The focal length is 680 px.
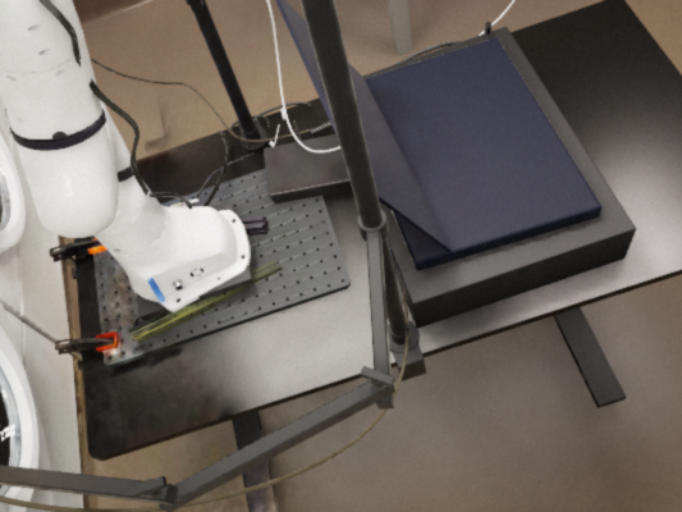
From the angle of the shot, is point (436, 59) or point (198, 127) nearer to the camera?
point (436, 59)

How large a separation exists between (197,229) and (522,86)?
1.988 feet

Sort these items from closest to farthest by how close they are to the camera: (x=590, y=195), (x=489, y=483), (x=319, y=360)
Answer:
(x=590, y=195)
(x=319, y=360)
(x=489, y=483)

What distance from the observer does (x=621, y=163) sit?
120.5 centimetres

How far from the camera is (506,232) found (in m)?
1.044

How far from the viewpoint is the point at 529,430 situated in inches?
68.73

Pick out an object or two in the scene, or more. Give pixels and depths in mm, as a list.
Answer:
- navy rectangular slab (484,154): 1120 mm

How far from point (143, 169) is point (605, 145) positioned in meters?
0.898

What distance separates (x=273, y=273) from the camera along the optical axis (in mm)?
1201

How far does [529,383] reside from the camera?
180.4 centimetres

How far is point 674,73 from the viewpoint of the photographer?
1.278m

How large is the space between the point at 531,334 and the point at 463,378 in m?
0.223

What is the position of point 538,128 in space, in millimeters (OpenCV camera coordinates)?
(324, -210, 1126)

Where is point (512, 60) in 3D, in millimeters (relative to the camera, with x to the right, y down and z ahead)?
(310, -353, 1235)

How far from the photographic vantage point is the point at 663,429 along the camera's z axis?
169.5 cm

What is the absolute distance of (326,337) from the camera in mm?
1140

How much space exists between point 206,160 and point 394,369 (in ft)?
2.735

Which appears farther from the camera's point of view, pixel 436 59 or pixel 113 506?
pixel 113 506
